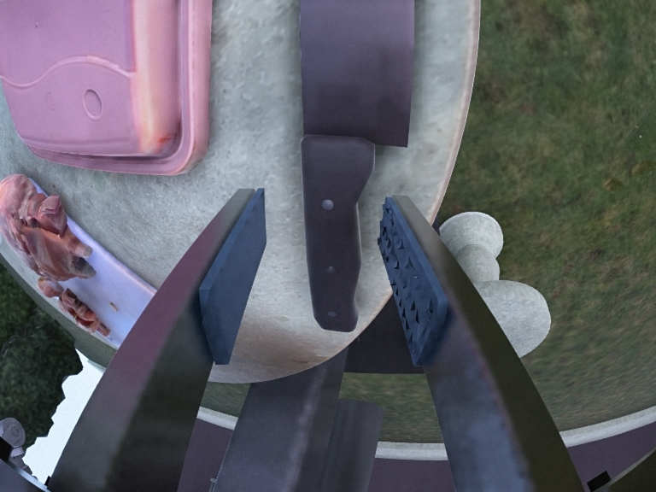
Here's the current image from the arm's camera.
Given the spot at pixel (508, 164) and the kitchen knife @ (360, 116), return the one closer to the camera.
The kitchen knife @ (360, 116).
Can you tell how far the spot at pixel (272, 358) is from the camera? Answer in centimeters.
Approximately 23.4 centimeters.
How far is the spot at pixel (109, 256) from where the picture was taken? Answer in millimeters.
Approximately 184 millimeters.
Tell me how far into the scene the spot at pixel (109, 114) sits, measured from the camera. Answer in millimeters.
Approximately 85 millimeters.
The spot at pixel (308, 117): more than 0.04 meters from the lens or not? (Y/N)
Y.
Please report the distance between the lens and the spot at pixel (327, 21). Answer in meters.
Approximately 0.065 meters.
